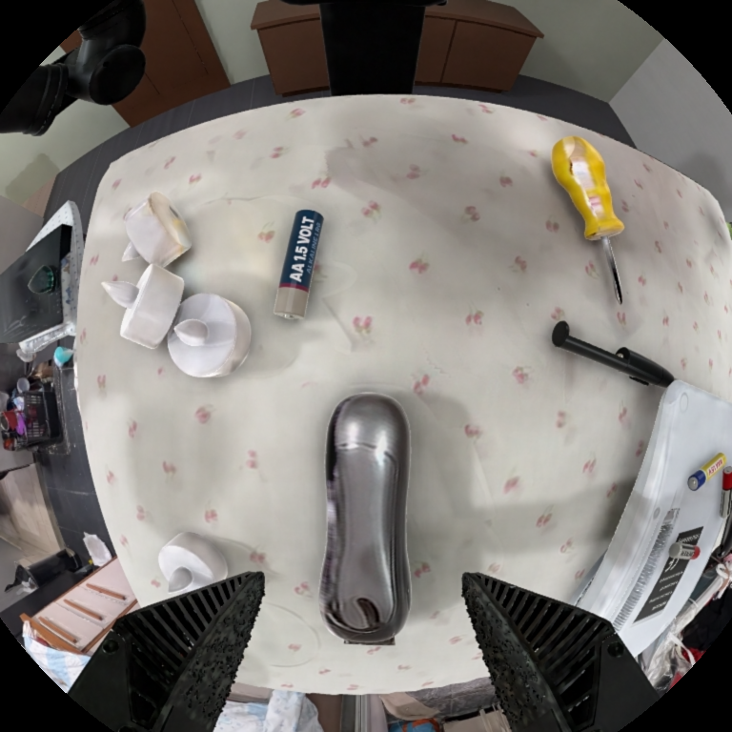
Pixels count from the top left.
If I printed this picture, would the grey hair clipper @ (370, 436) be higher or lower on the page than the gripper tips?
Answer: higher
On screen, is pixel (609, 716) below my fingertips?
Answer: yes
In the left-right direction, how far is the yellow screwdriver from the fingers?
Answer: 0.113 meters to the right
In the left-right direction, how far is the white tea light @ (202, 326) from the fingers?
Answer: 0.065 meters to the left
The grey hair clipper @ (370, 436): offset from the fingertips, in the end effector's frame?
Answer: 0.002 meters to the right, then 0.044 meters up, then 0.020 meters forward
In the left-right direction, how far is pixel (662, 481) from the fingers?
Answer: 0.158 meters to the right
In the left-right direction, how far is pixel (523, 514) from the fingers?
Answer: 0.083 meters to the right
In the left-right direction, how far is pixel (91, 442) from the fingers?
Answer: 0.173 meters to the left
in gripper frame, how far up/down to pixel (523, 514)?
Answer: 0.011 meters down
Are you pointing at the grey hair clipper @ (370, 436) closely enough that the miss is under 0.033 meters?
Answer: no
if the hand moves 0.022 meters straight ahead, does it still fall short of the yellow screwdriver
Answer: yes
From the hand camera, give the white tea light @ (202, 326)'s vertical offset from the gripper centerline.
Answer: 0.085 meters up
